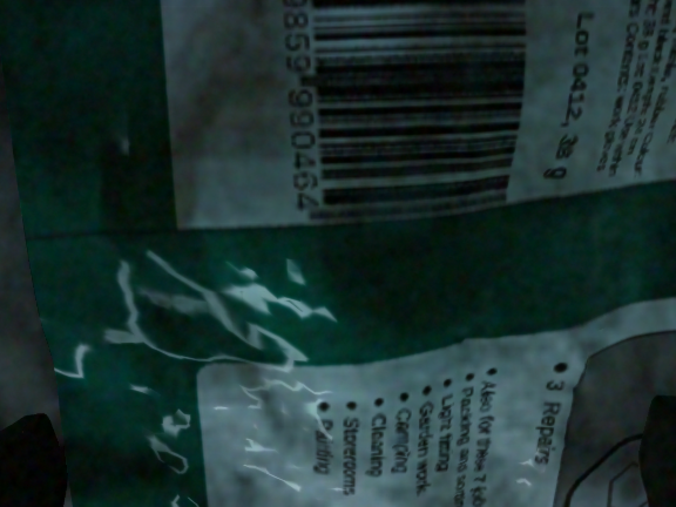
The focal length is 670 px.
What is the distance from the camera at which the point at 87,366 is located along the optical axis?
0.09 metres

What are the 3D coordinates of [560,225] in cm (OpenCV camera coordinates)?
(3.3, -0.4, 9.8)

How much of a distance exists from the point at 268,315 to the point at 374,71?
1.35 inches

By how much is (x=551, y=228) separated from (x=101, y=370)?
66 millimetres

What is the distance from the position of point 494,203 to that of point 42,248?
5.9 centimetres

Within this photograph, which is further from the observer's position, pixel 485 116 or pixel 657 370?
pixel 657 370

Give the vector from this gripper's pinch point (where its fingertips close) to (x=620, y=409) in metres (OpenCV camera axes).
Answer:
(0.045, -0.003, 0.008)

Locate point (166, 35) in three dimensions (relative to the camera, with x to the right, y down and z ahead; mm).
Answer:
(-21, -26, 80)

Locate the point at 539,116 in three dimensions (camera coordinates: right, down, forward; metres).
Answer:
(0.027, -0.018, 0.088)

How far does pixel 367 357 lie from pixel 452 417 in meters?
0.02

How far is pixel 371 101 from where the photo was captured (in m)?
0.08

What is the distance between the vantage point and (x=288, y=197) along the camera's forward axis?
0.275 ft

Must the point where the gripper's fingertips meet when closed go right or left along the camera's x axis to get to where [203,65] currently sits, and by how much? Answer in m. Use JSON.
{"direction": "left", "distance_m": 0.018}

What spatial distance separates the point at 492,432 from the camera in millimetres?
107

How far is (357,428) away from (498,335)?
25mm

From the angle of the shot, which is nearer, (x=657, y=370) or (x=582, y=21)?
(x=582, y=21)

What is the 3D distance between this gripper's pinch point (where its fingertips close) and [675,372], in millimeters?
58

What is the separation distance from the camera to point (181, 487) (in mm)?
98

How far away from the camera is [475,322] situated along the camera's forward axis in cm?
9.7

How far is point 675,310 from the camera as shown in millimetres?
114

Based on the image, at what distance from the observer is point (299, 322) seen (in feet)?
0.29

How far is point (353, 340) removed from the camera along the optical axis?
0.09 metres

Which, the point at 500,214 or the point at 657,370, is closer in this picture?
the point at 500,214

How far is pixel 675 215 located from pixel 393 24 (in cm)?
6.0
